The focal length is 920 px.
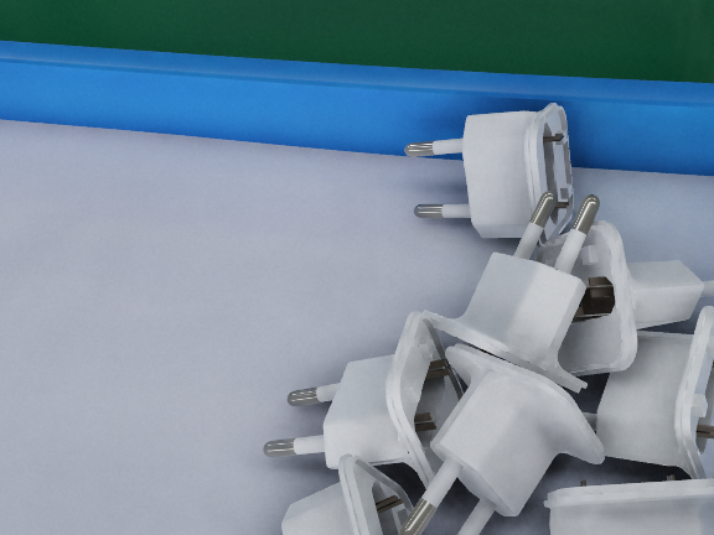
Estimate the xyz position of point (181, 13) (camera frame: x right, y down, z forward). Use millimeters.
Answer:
(-68, -99, 358)

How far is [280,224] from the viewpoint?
26.4 centimetres

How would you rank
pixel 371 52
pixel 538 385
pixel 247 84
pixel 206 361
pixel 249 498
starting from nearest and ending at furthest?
pixel 538 385
pixel 249 498
pixel 206 361
pixel 247 84
pixel 371 52

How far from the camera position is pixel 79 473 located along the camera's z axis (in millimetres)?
223

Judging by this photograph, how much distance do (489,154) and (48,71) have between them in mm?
141

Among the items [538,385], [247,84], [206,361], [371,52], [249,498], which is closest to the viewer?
[538,385]

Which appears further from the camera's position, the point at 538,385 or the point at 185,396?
the point at 185,396

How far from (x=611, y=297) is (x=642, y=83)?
6.5cm

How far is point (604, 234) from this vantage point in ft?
0.652

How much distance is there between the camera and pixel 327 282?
0.250 metres

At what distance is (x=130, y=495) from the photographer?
0.715ft

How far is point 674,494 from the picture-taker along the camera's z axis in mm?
172

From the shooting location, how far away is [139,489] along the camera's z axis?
21.9 cm

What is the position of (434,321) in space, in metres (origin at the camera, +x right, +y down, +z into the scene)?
(0.018, 0.012, 0.211)

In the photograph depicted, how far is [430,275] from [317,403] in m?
0.049

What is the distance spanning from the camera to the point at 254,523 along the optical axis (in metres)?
0.211

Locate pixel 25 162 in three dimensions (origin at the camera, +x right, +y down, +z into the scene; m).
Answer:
(-0.105, -0.033, 0.289)

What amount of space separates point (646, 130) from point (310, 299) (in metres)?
0.103

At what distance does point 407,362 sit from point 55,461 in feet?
0.312

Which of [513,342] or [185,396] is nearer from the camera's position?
[513,342]

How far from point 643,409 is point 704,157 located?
0.090 metres

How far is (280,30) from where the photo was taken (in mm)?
345

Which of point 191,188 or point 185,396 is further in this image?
point 191,188
